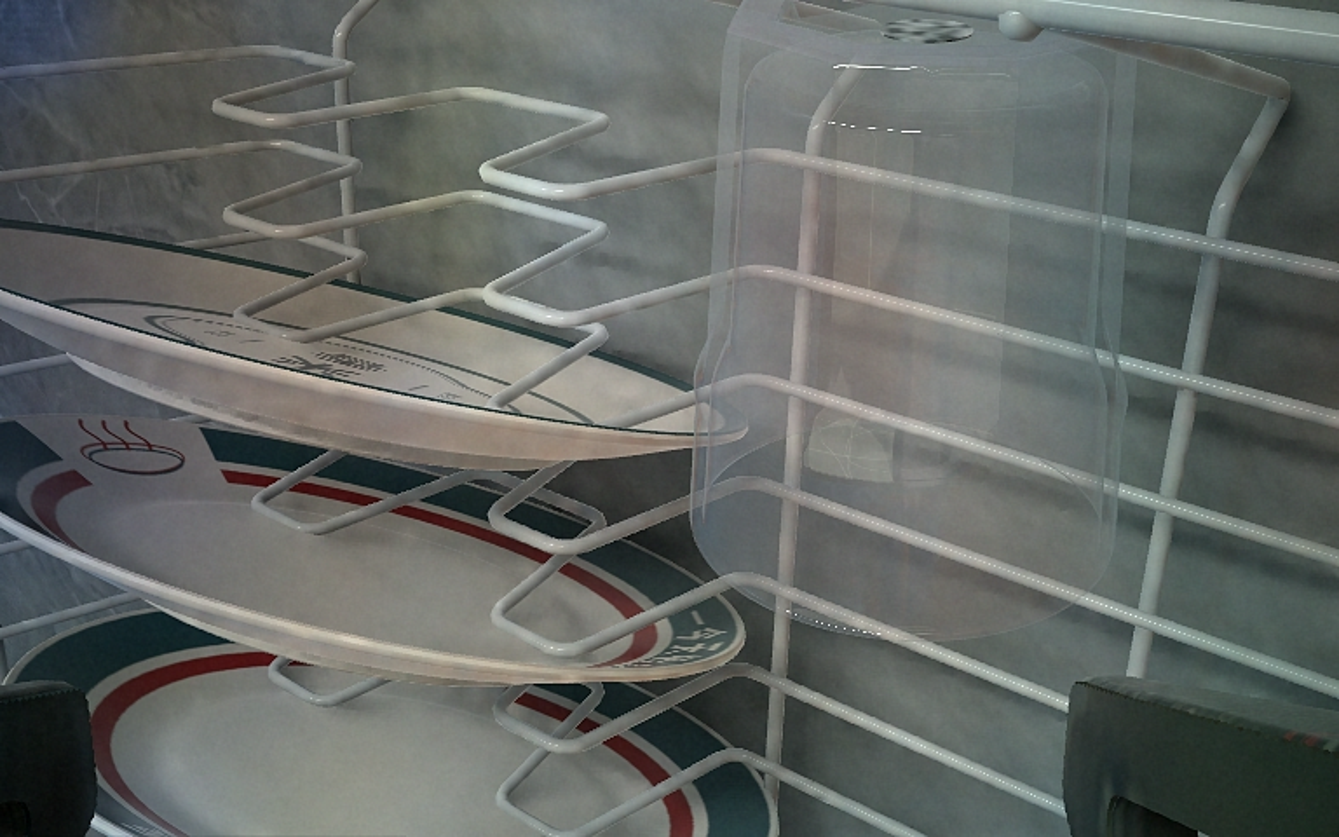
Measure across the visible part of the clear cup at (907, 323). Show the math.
Physical size ≈ 6.5 cm
Edges: (709, 306), (1119, 342)
Apparent size = √((1119 − 709)² + (342 − 306)²) = 412 px
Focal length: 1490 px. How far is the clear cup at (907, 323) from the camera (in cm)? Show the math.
Depth = focal length × physical size / apparent size = 1490 × 6.5 / 412 = 23.5 cm
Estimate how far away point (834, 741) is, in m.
0.39
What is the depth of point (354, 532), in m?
0.38
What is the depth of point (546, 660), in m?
0.32
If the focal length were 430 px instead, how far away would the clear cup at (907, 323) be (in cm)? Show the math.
Depth = focal length × physical size / apparent size = 430 × 6.5 / 412 = 6.8 cm
